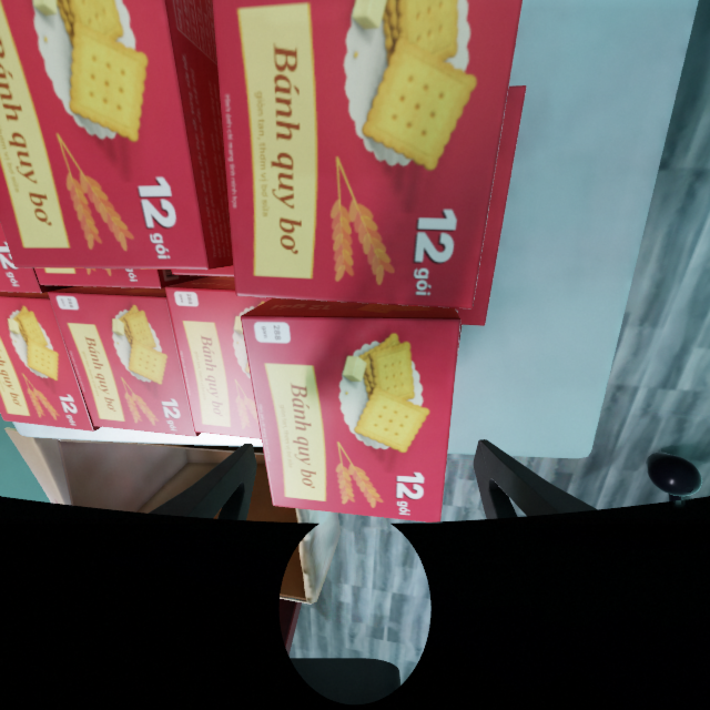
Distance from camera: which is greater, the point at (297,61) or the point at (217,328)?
the point at (217,328)

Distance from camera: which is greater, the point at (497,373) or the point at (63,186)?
the point at (497,373)

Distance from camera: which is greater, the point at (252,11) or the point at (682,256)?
the point at (682,256)

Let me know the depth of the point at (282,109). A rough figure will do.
10 centimeters

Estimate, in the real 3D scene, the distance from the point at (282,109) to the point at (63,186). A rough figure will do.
9 centimeters

